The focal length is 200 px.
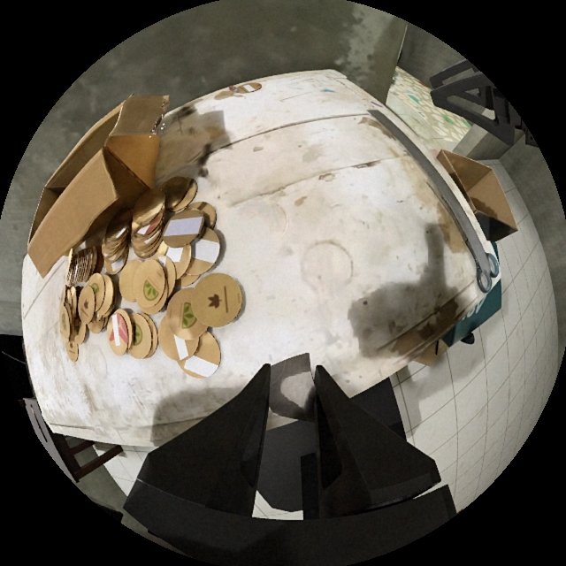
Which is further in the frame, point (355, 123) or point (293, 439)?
point (293, 439)

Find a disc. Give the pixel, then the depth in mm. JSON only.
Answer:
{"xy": [226, 303], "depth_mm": 190}

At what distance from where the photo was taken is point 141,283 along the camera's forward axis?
0.19 metres

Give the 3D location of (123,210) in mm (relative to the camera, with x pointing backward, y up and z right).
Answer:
(-212, 105, -232)

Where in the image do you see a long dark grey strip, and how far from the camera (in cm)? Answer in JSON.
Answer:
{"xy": [409, 142], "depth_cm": 22.2}

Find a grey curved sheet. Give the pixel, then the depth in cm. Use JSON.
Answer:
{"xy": [294, 386], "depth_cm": 9.2}

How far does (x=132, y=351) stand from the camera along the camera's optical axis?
185mm

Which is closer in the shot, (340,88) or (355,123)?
(355,123)

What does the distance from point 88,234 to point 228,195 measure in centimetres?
26.6

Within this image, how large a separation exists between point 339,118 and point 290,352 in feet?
1.14

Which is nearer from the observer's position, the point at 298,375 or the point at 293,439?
the point at 298,375

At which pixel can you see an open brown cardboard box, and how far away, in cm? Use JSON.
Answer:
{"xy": [82, 209], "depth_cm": 13.9}

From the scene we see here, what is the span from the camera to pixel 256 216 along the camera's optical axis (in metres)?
0.21

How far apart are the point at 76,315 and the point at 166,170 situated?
0.27m

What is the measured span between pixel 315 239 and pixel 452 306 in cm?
19.2

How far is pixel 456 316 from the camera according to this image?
7.17 inches

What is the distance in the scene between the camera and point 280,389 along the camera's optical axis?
92 millimetres

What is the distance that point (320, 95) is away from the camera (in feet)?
0.83

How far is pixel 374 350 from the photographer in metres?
0.18

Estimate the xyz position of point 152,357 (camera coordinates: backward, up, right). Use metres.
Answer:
(-0.188, -0.088, -0.153)

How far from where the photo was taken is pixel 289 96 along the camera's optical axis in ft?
0.83
